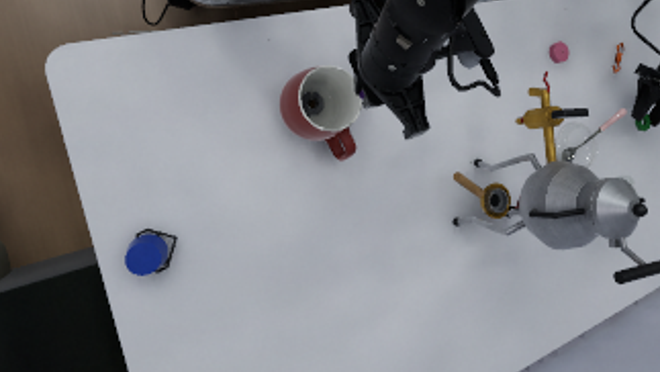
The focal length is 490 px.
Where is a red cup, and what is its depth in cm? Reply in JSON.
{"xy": [332, 95], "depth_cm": 67.9}
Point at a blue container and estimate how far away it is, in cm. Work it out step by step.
Location: (144, 258)
Opposite edges: (127, 247), (171, 259)
Size in the image = √((171 - 127)² + (259 - 247)²) = 46 px
True size ≈ 5.2 cm
Depth = focal length × true size / size in the image = 490 × 5.2 / 46 = 55.4 cm
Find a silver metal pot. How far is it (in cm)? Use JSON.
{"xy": [571, 209], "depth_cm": 56.4}
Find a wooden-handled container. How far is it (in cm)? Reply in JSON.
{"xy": [462, 178], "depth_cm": 69.6}
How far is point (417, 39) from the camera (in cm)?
36.1
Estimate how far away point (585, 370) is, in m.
0.766
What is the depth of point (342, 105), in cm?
67.3
